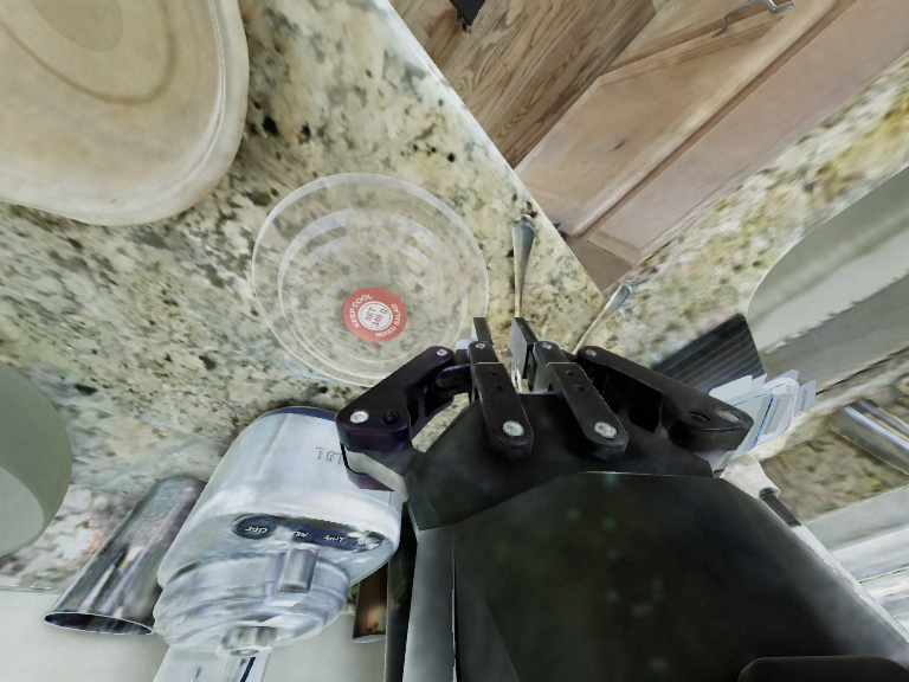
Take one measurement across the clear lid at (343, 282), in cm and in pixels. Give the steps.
Actual span: about 20.2 cm
Edge pixels: (264, 317), (468, 229)
Apparent span = sqrt((468 - 264)^2 + (317 - 229)^2) = 222 px
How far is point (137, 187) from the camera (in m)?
0.162
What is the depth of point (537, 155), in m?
0.838
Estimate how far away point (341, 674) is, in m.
0.442
